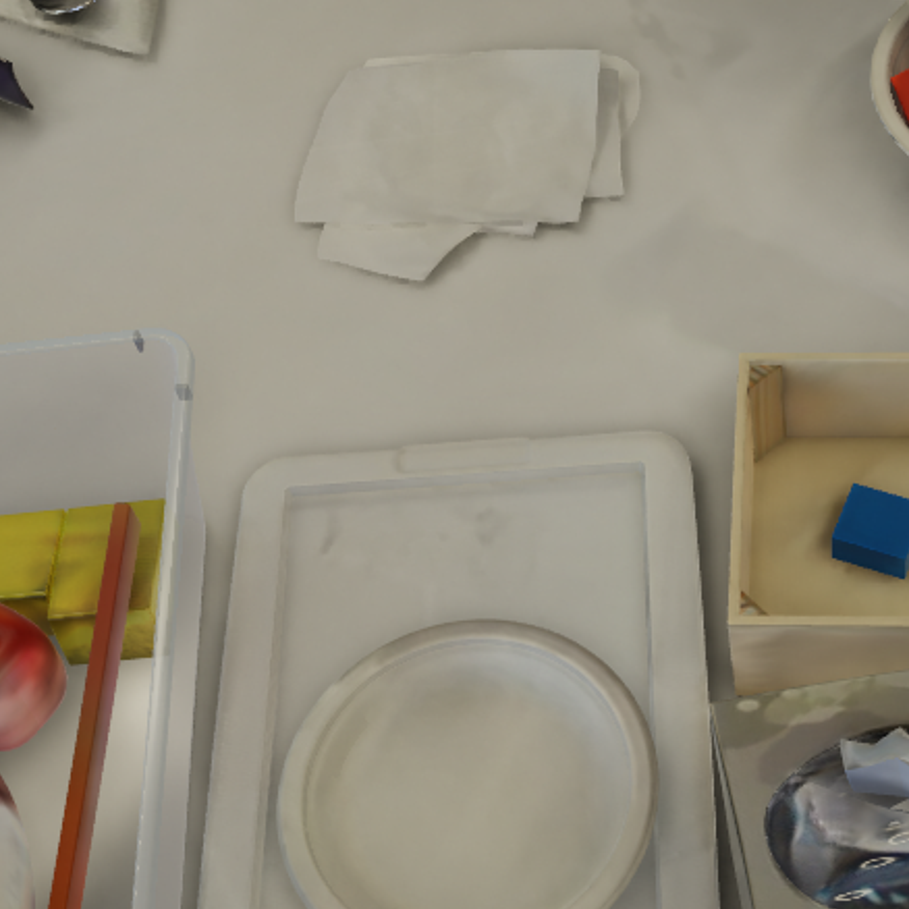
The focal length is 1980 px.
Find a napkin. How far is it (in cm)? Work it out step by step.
Location: (484, 150)
Edges: (305, 164), (620, 164)
Apparent size = 620 - 305 = 315 px
Actual size ~ 16.1 cm
Depth = focal length * actual size / apparent size = 1980 * 16.1 / 315 = 101.2 cm
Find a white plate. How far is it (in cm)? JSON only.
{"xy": [548, 764], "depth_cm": 80.3}
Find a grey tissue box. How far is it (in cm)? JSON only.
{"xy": [854, 843], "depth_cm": 64.3}
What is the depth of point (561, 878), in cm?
77.4
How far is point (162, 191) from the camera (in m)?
1.011
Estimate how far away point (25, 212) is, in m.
1.012
